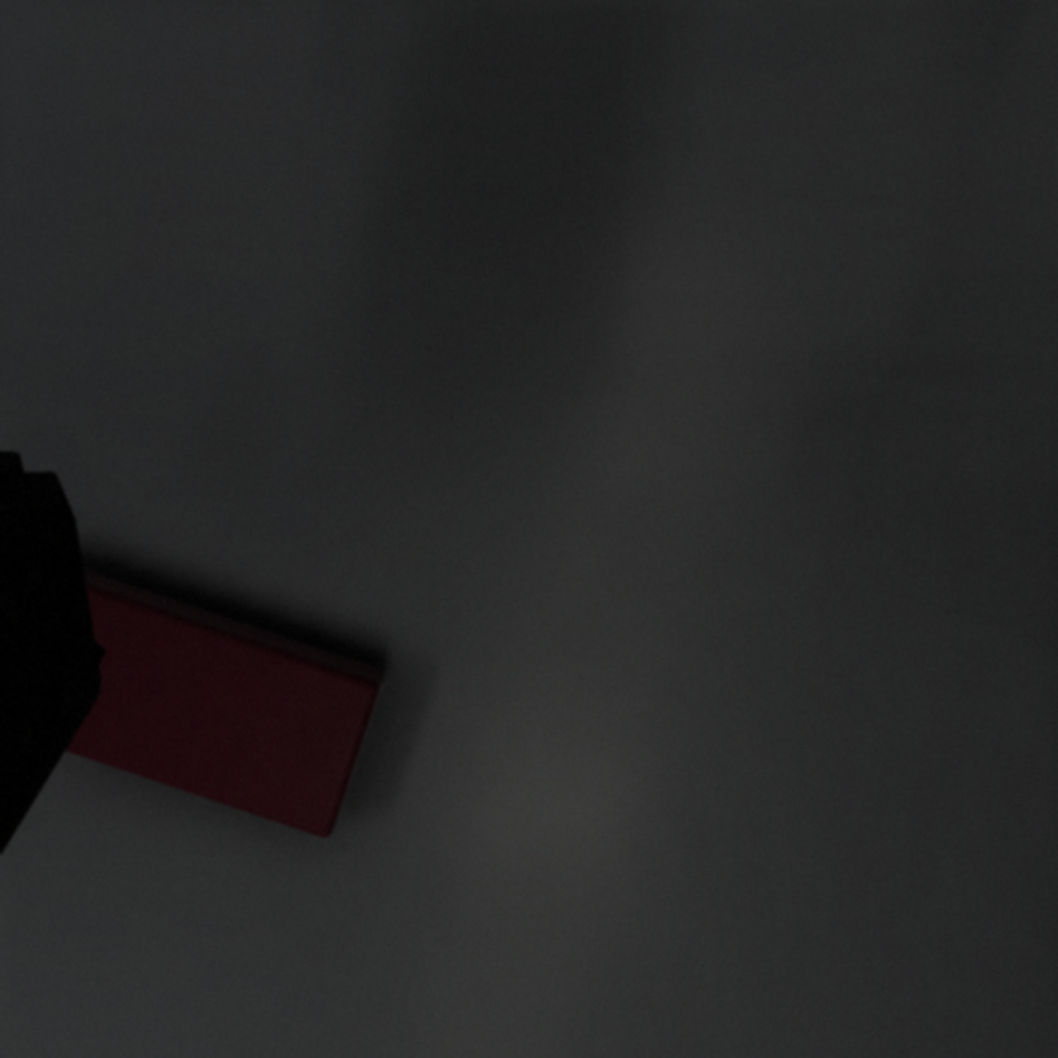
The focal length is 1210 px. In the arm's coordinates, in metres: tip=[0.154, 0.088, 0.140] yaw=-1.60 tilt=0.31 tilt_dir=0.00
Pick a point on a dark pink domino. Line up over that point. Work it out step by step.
Dark pink domino: at (215, 700)
Spot straight below the gripper: (591, 464)
Gap right in the image: about -0.043 m
Gap up in the image: about -0.025 m
Image right, in the arm's axes = (cos(yaw), sin(yaw)) = (cos(-1.60), sin(-1.60)) = (-0.029, -1.000)
Image up, in the arm's axes = (-sin(yaw), cos(yaw)) = (1.000, -0.029)
Move = gap right * image right + gap up * image up = -0.043 * (-0.029, -1.000) + (-0.025) * (1.000, -0.029) = (-0.024, 0.044) m
New position = tip + move = (0.154, 0.088) + (-0.024, 0.044) = (0.130, 0.132) m
Length of the move = sqrt((-0.024)^2 + 0.044^2) = 0.050 m
Lined up already (within 0.02 m)? 0.050 >= 0.02, so no
